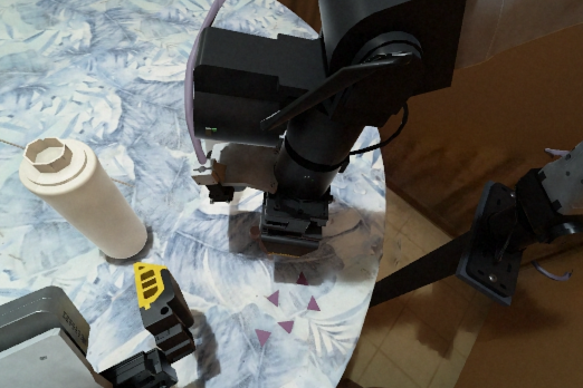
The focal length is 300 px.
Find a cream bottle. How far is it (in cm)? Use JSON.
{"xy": [63, 174], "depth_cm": 24.2}
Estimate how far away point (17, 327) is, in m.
0.143
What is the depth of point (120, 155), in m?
0.469
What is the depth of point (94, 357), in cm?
34.0
